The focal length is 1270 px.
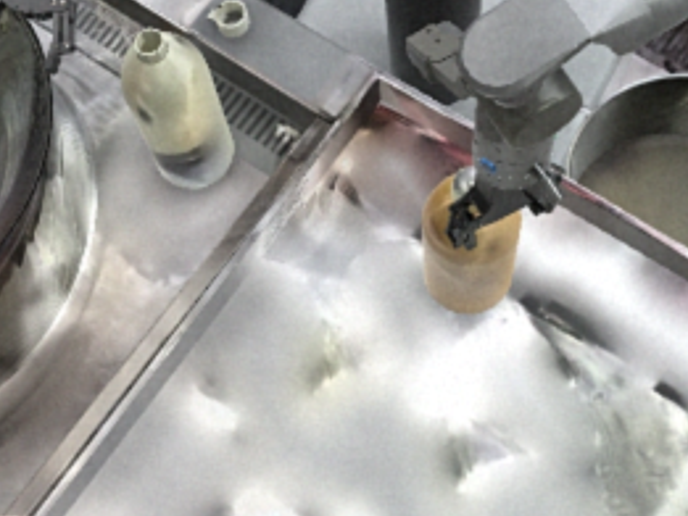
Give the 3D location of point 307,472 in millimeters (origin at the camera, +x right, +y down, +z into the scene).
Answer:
(-40, 223, 1324)

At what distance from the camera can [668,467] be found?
4.284 feet

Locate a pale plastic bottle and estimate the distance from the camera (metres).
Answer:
[167, 103], 1.248 metres

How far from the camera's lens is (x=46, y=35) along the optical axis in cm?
152.4

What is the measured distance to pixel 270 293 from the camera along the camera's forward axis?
4.563ft

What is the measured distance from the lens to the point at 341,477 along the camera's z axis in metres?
1.320

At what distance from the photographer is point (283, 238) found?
1.411 m

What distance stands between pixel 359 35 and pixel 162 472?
913mm

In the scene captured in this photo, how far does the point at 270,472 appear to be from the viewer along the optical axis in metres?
1.326

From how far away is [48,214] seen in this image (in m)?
1.339

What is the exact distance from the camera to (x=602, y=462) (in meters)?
1.311

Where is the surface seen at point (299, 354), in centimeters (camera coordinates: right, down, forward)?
(-5.0, 10.3, 136.6)
